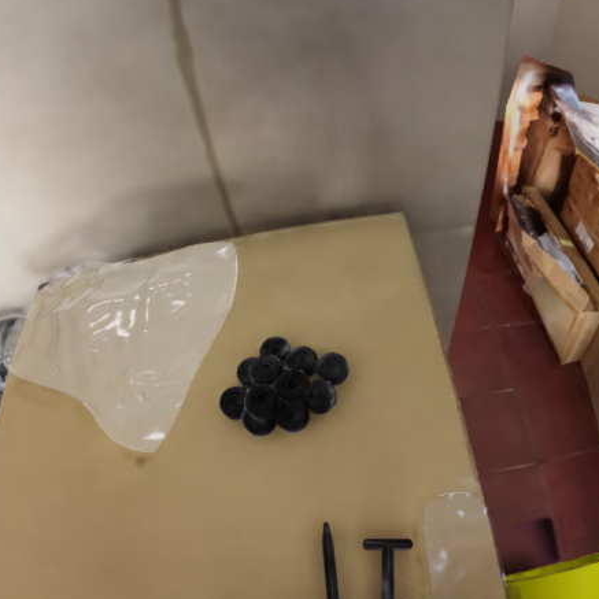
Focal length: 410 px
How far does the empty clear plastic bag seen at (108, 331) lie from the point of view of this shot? It's roughly 20.0 centimeters from the lens.
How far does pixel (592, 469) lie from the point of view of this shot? It's roughly 87.3 centimeters from the lens.
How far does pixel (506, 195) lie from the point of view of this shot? It's roughly 143.2 centimeters from the lens.
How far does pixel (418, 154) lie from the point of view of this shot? It's roughly 22.7 centimeters from the lens.
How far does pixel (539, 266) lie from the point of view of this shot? It's roughly 106.3 centimeters from the lens.
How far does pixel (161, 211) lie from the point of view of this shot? It's roughly 25.5 centimeters from the lens.
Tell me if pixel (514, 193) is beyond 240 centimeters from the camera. No
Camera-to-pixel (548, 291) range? About 110.2 centimeters.
